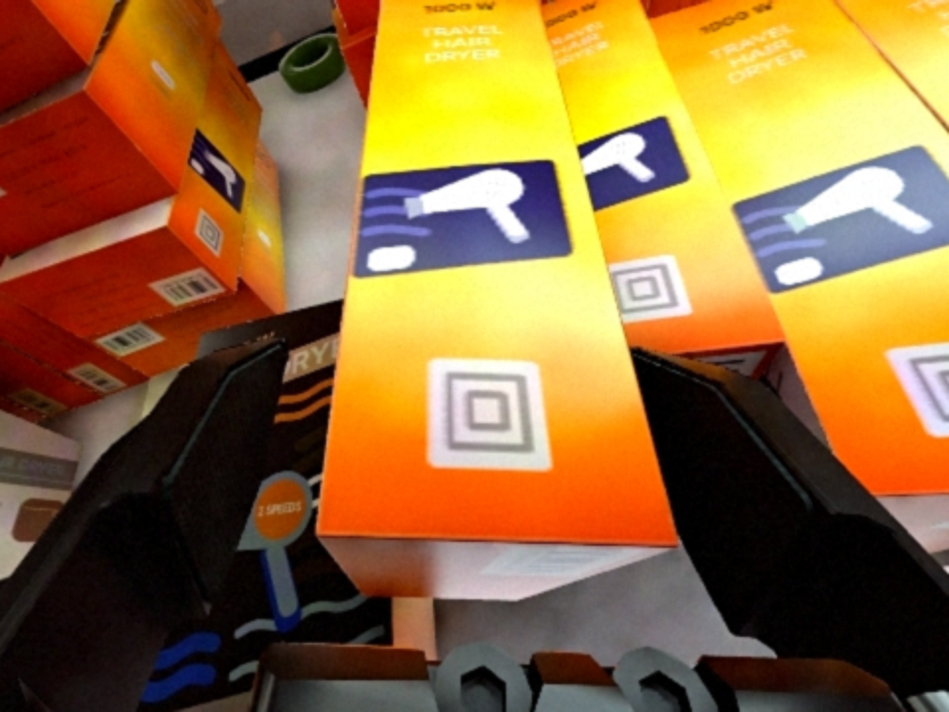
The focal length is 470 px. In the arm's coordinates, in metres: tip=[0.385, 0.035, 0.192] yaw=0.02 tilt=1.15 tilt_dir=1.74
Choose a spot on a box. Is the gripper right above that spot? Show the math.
Box: at (155, 248)
Where the gripper would land: (509, 469)
Offset right in the picture ~ -0.159 m
Offset up in the picture ~ 0.106 m
Picture right, in the arm's axes = (cos(yaw), sin(yaw)) = (cos(0.02), sin(0.02)) = (1.000, 0.020)
Picture up, in the arm's axes = (-sin(yaw), cos(yaw)) = (-0.020, 1.000)
Move = offset right * picture right + offset up * picture up = -0.159 * (1.000, 0.020) + 0.106 * (-0.020, 1.000) = (-0.161, 0.103) m
Goal = tip + move = (0.385, 0.035) + (-0.161, 0.103) = (0.224, 0.138) m
Length of the move = sqrt((-0.161)**2 + 0.103**2) = 0.191 m
Lined up (within 0.02 m)? 0.191 >= 0.02, so no
